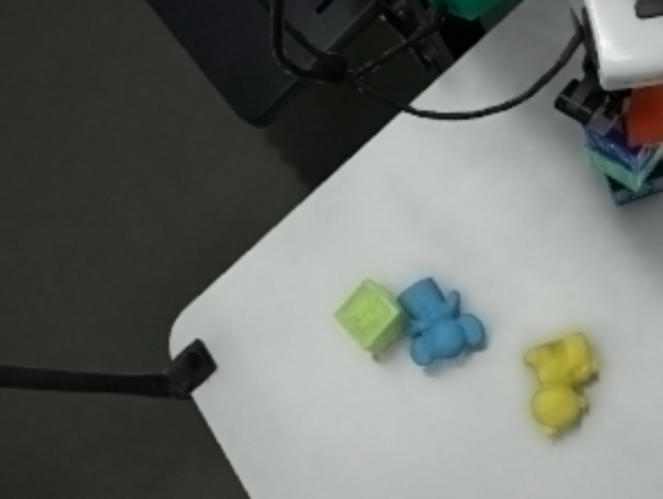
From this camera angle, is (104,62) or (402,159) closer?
(402,159)

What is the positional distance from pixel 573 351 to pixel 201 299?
1.495 feet

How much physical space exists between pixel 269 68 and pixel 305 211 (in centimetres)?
17.5

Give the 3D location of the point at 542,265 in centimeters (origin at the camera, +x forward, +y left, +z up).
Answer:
(72.9, -22.3, -1.6)

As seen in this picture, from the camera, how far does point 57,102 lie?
216.3cm

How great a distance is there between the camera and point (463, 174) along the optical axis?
31.00 inches

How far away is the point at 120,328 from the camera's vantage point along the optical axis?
1.887 metres

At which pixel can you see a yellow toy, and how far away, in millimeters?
(558, 394), 666 millimeters

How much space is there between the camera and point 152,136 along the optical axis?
6.504 ft

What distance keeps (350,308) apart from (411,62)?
2.800 feet

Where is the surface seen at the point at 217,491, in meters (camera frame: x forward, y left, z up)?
(1.674, 0.250, -0.541)

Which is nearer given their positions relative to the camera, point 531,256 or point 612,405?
point 612,405

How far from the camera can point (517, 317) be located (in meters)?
0.730

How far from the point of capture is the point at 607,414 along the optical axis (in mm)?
674

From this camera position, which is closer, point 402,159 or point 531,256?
point 531,256

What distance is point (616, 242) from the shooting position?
0.701m

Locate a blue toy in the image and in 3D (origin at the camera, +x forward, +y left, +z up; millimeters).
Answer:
(425,296), at (744, -100, -49)

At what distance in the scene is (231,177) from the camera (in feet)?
6.046

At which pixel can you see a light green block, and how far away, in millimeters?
(364, 321), 743 millimeters

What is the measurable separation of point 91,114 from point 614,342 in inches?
69.84
